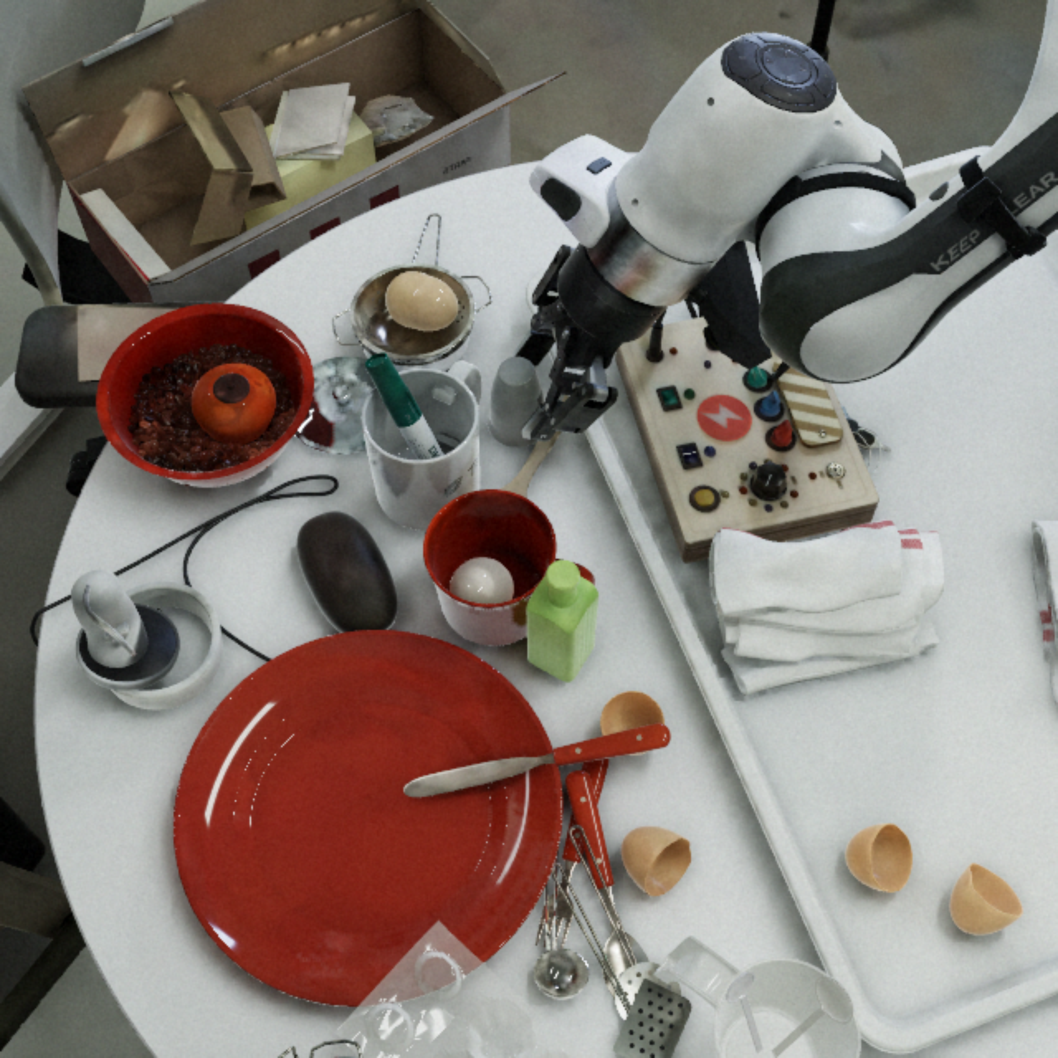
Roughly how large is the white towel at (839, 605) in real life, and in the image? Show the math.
True span ≈ 15.5 cm
Edges: (716, 612), (938, 601)
Span in pixels = √((938 − 716)² + (612 − 601)²) = 222 px
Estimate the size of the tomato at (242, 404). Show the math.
True span ≈ 6.2 cm
Edges: (191, 404), (276, 404)
Span in pixels = 276 − 191 = 85 px
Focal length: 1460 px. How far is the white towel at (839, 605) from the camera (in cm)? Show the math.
Depth = focal length × true span / span in pixels = 1460 × 15.5 / 222 = 101.9 cm
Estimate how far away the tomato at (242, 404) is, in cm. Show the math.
Depth = focal length × true span / span in pixels = 1460 × 6.2 / 85 = 106.5 cm
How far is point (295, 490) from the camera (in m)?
1.116
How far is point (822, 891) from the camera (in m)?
0.953
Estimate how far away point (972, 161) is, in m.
0.809
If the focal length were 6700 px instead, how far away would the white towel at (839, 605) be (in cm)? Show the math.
Depth = focal length × true span / span in pixels = 6700 × 15.5 / 222 = 467.8 cm
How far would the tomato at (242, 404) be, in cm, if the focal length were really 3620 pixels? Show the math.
Depth = focal length × true span / span in pixels = 3620 × 6.2 / 85 = 264.0 cm
